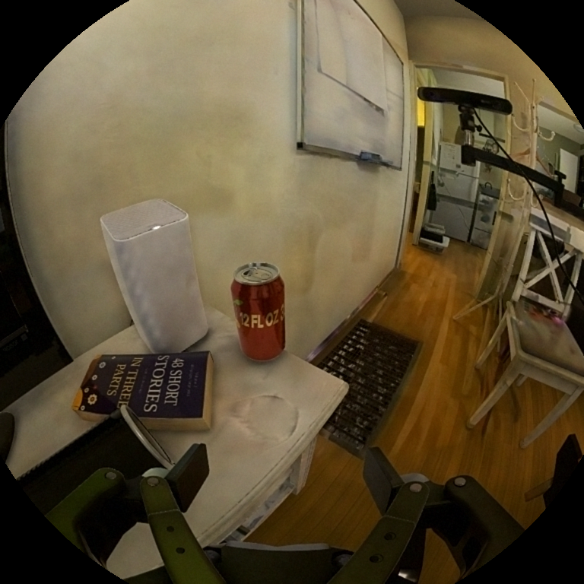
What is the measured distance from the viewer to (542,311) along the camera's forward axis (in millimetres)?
632

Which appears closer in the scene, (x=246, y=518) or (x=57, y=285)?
(x=57, y=285)

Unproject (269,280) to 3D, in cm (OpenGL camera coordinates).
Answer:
(-2.4, 1.3, -24.6)

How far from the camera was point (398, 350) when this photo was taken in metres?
1.234

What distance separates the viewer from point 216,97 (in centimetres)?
35.9

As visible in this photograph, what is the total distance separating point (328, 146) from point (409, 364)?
1.118m

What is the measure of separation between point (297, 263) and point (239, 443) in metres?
0.670

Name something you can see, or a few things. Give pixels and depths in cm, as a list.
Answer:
- white router tower (157, 268): 23.6 cm
- red soda can (254, 279): 25.6 cm
- purple paperback book (173, 391): 22.0 cm
- chair seat (534, 329): 54.5 cm

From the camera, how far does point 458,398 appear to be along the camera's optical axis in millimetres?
862

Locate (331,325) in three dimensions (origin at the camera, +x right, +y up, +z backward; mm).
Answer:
(225, -190, -1273)

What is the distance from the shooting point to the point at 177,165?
1.221 ft

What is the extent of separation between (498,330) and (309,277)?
1048 mm

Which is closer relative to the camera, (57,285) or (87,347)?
(57,285)

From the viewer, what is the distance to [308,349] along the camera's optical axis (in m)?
1.129

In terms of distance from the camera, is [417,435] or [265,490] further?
[417,435]

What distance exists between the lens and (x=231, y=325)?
37.0 cm

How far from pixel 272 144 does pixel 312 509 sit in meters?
1.142

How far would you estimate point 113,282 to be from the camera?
34.9 cm
